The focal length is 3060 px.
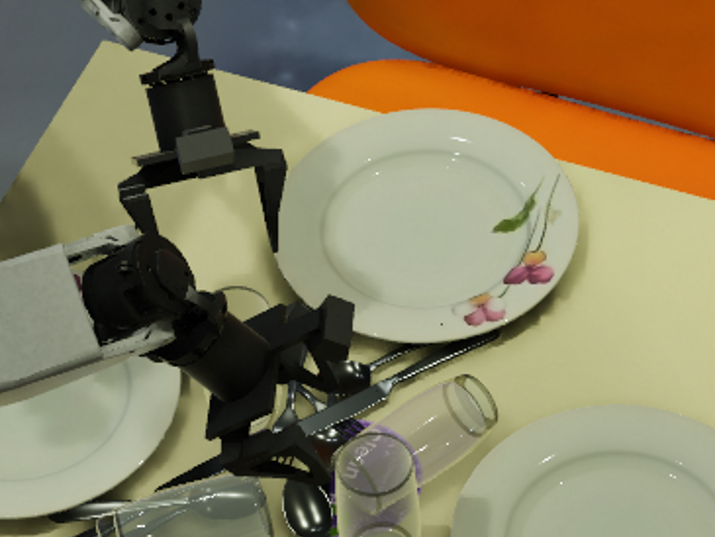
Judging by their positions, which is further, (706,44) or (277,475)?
(706,44)

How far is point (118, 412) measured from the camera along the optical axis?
260.1 cm

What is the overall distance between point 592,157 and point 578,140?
0.096 feet

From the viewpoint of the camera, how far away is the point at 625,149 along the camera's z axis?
3.15 metres

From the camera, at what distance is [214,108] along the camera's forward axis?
8.143ft

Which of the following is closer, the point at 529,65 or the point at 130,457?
the point at 130,457

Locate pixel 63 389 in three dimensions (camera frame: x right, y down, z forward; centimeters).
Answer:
(-25.2, 10.3, 262.3)

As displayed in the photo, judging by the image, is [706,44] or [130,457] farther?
[706,44]

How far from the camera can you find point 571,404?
8.518 ft

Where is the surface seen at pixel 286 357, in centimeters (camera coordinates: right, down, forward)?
(-5.4, 6.8, 232.9)

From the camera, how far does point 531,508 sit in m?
2.52

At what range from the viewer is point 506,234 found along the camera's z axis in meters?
2.71

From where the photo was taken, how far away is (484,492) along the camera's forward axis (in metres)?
2.51

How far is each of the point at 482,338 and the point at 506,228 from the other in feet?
0.40

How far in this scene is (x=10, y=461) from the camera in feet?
8.45

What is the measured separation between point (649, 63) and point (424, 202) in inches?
18.72

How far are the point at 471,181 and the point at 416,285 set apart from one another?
13.1cm
